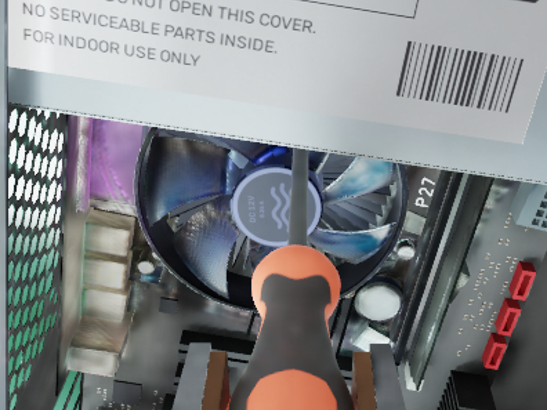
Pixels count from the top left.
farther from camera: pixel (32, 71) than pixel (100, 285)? No.
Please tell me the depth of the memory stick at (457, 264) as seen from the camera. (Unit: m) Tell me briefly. The memory stick at (457, 264) lies at roughly 0.323 meters from the camera.
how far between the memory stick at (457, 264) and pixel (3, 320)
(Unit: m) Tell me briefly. Between the memory stick at (457, 264) and pixel (3, 320), the distance is 0.192 meters.
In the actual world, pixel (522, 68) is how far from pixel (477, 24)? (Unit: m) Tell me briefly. From pixel (522, 68) to pixel (477, 24) it is 0.014 meters.
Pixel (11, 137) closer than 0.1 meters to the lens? No.
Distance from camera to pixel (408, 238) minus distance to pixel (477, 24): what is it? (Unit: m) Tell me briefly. From the camera, pixel (408, 238) is more distant than pixel (477, 24) by 0.180 meters.
